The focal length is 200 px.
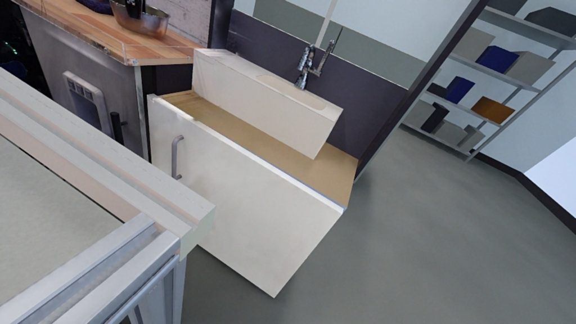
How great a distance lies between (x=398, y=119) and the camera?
393 mm

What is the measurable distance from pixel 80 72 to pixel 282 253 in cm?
60.5

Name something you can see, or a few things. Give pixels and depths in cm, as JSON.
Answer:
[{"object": "white panel", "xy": [253, 201], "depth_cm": 42.4}]

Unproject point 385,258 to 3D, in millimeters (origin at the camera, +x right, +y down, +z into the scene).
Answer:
(428, 426, 873)

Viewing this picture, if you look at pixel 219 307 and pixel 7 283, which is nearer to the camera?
pixel 7 283

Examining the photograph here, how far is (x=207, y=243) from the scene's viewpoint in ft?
1.95

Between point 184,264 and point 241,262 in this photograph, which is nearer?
point 184,264

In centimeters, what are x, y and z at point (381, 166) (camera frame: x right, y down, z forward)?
(74.7, 3.4, 157.9)

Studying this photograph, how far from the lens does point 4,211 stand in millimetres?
159

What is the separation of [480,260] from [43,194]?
65.19 inches

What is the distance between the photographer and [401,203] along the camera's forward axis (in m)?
1.26

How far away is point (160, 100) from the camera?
41.4cm

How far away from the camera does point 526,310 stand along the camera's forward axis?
0.92m

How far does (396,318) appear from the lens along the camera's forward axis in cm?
68.7

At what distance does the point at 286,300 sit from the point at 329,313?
0.15 meters

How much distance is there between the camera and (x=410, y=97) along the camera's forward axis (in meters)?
0.37

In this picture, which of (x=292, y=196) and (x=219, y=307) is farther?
(x=219, y=307)

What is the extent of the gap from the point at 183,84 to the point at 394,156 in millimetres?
1851
